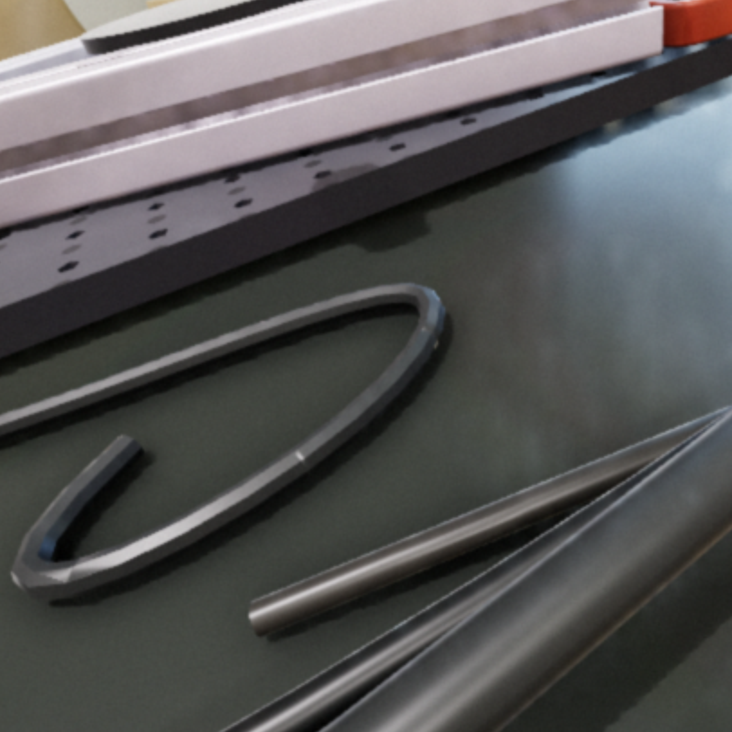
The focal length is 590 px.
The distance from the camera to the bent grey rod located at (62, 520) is 116 mm.
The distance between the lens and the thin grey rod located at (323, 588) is 87 mm.
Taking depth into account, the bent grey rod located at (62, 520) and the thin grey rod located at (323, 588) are 57 mm apart.
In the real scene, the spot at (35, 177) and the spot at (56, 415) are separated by 99 mm, point to point.
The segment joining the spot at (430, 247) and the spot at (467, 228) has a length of 14 mm.
